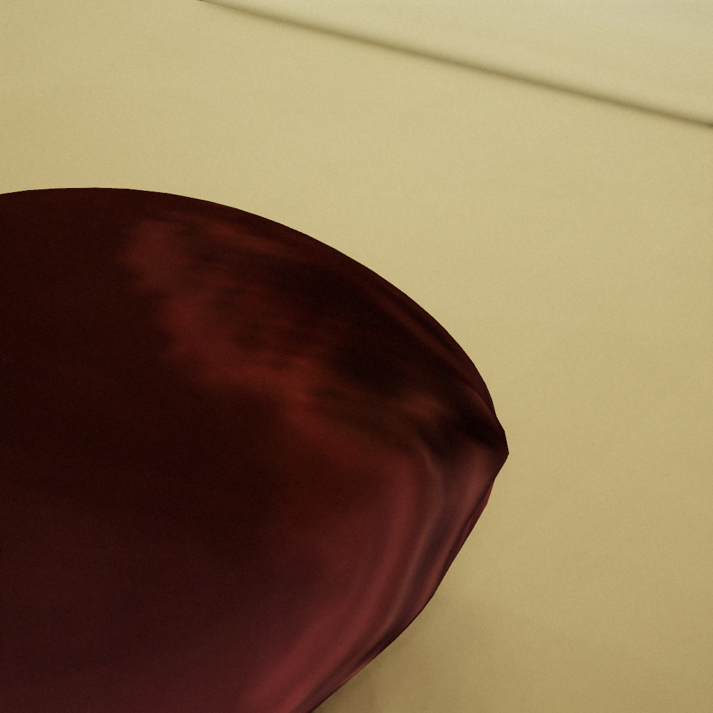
Prompt: Is the spot at pixel (384,212) nearer to the point the photo was taken from than the spot at pixel (444,544)?
Response: no

Prompt: How far back from the lens is the spot at pixel (194,222) in centimeters?
Response: 29.9 cm

Prompt: I wonder if the spot at pixel (292,670) is further away from the camera than the spot at pixel (391,647).
Response: no

Prompt: Estimate the distance that separates the spot at pixel (292,670) and the spot at pixel (391,647). Answer in centimeters.
Response: 6.2 cm

Prompt: Of the two, the spot at pixel (512,524) and the spot at pixel (161,519), which one is farther back?
Response: the spot at pixel (512,524)

Prompt: How far is it from the spot at pixel (194,222) over to the spot at pixel (161,519) in centimeters?
Response: 5.3 cm

